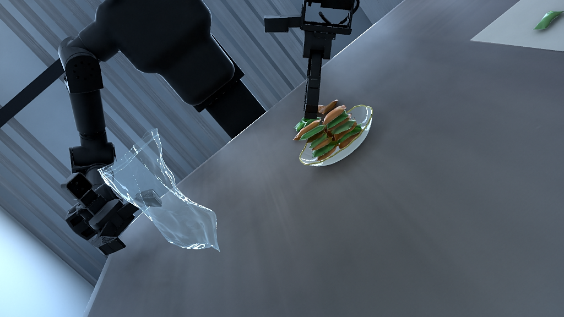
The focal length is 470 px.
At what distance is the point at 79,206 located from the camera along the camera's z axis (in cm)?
111.3

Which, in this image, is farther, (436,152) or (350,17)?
(350,17)

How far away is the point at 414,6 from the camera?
1256mm

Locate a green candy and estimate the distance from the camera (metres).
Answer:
(547, 22), 0.691 metres

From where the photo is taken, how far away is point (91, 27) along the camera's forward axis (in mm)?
1245

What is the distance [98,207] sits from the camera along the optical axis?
1.08 m

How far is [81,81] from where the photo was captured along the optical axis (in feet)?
4.08

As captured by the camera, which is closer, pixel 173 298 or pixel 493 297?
pixel 493 297

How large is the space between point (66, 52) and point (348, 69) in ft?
2.41

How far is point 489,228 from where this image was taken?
0.46 m

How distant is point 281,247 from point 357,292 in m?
0.21

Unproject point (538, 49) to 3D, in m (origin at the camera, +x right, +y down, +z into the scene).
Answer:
(0.360, -0.153, 0.664)

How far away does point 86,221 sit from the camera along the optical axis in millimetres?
1119

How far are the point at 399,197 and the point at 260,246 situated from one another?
25.4cm

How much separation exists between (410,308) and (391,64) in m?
0.68

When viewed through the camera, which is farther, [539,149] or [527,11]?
[527,11]

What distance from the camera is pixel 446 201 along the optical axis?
0.54 metres

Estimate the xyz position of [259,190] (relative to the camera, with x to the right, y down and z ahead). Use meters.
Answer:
(-0.046, 0.065, 0.954)

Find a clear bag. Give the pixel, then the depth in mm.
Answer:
(148, 176), 745 mm
